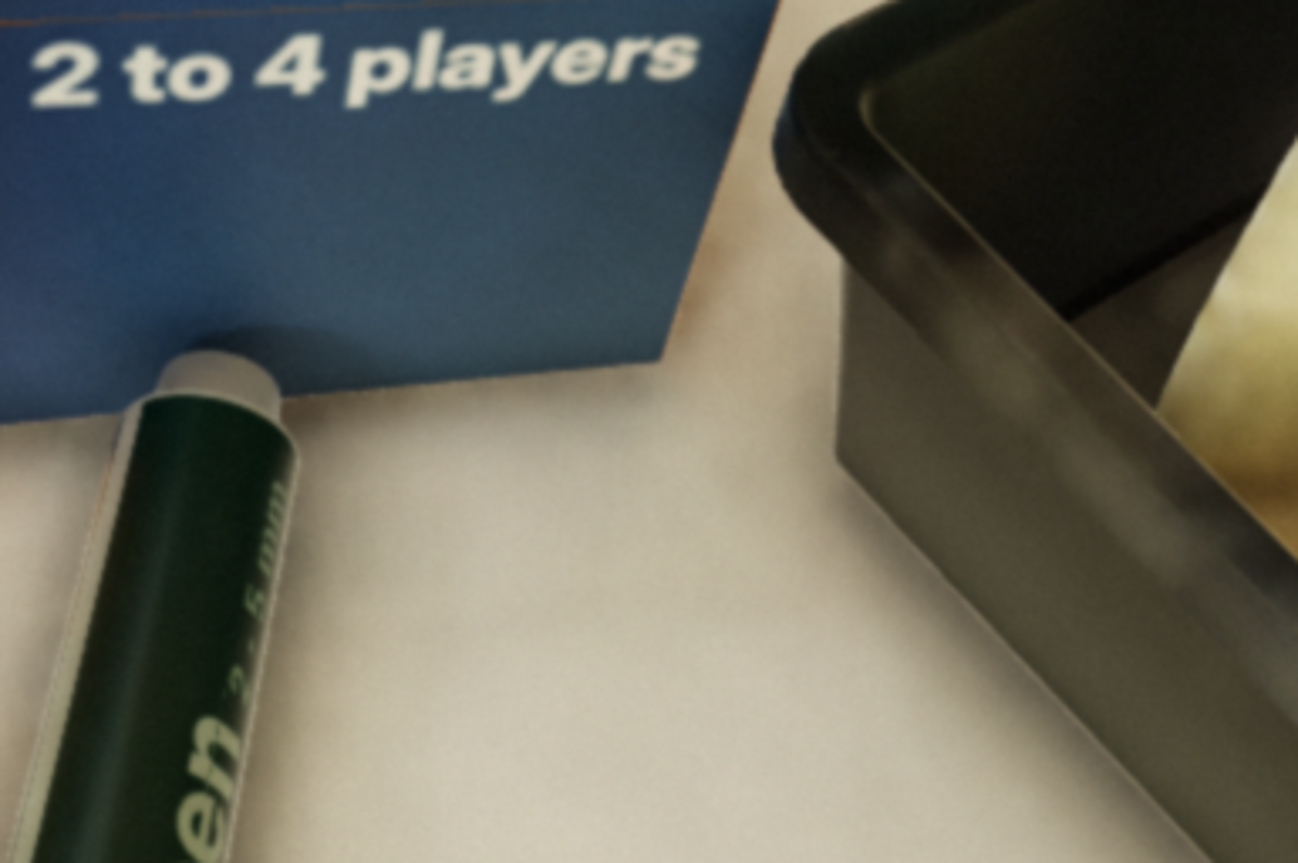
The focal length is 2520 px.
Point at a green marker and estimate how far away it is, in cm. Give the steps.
Position in the image: (173, 510)
Endpoints: (20, 811), (228, 849)
Size in the image = √((228 − 20)² + (849 − 811)²) = 211 px
Physical size ≈ 1.7 cm
Distance = focal length × physical size / size in the image = 2520 × 1.7 / 211 = 20.3 cm
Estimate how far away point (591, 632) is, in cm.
24.2
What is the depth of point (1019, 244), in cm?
25.3
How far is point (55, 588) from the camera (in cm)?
23.2
